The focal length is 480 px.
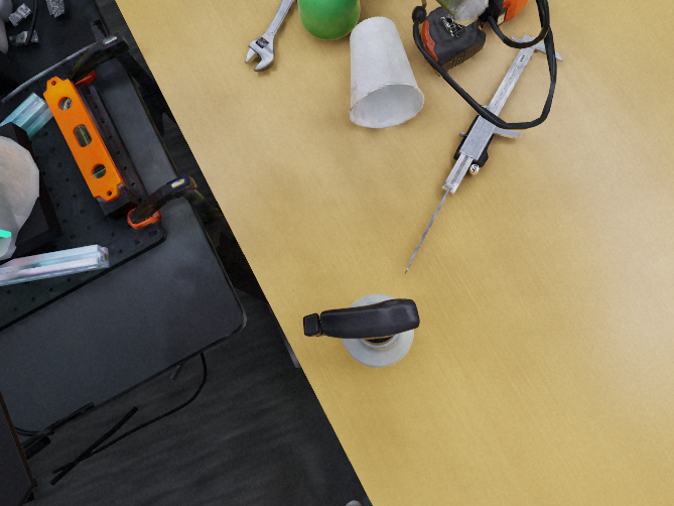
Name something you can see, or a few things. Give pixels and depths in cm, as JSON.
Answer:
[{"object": "silver adjustable wrench", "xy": [267, 52], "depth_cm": 65.0}, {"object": "white paper cup", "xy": [393, 78], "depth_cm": 54.7}, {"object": "silver caliper", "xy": [484, 133], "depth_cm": 59.4}, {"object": "orange spirit level", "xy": [60, 88], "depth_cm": 64.4}]

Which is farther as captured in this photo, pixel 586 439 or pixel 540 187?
pixel 540 187

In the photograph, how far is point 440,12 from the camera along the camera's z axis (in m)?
0.613

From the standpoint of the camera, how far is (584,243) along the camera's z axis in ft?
1.863

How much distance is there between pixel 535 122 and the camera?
1.331 ft

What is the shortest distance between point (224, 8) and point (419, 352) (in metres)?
0.535

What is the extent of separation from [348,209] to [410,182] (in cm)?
8.4

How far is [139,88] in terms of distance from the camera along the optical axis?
29.75 inches

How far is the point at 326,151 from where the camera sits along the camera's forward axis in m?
0.623

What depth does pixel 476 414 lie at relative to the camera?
1.763ft

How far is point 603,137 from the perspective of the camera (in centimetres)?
59.4

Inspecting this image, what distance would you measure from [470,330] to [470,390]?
2.69 inches

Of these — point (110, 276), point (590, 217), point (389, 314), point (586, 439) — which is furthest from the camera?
point (110, 276)

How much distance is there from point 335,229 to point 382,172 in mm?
93

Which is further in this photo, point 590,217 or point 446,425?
point 590,217

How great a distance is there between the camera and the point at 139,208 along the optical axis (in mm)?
609

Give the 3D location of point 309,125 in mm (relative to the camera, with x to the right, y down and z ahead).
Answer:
(-35, -165, 633)

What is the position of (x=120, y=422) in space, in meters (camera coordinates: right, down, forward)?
(-0.313, 0.246, 0.695)
